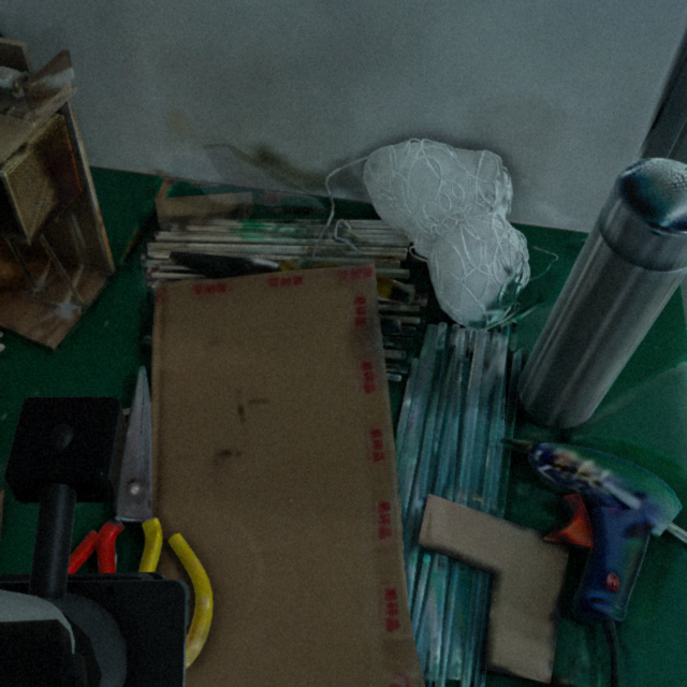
[INFO] distance from camera to point (x=532, y=160): 718 mm.
[INFO] d_depth(the blue orange glue gun at (x=640, y=501), point (x=68, y=670)): 414 mm.
[INFO] further back: point (x=382, y=203) or the small brown cardboard offcut at (x=526, y=627): Point (x=382, y=203).
